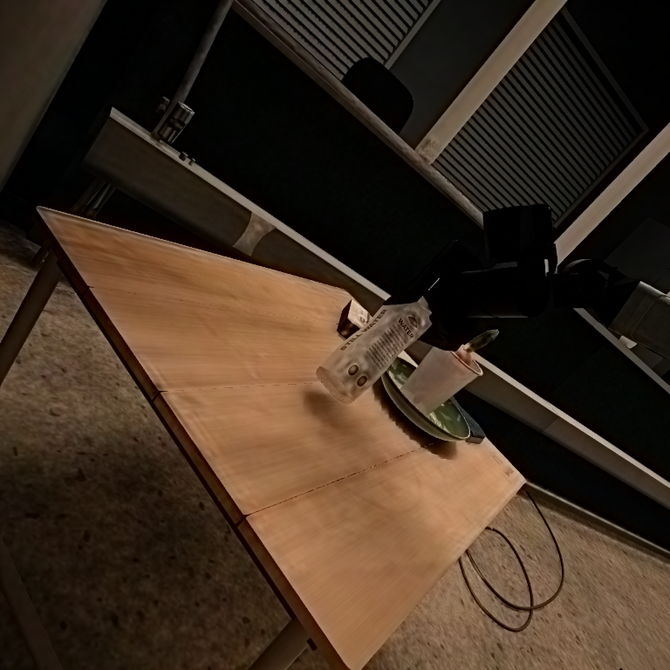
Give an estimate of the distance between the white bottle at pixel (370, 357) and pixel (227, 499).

288 millimeters.

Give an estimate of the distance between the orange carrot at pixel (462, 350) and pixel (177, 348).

477 millimeters.

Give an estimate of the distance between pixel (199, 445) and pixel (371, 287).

1169 millimeters.

